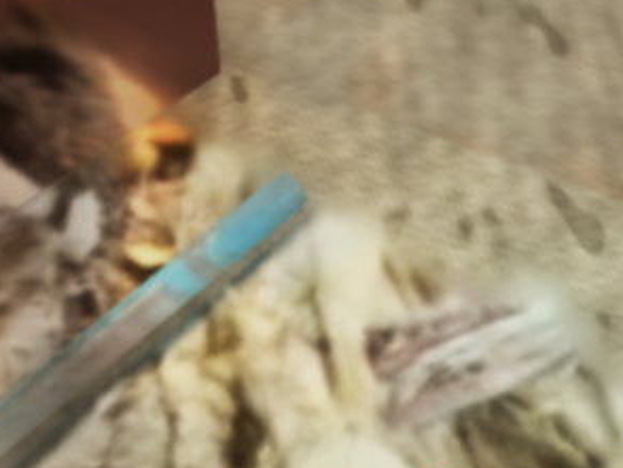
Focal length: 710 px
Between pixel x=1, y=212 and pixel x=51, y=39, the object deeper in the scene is pixel x=1, y=212.
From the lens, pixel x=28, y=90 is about 26.3 cm away.
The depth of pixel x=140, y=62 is 29.4 cm.
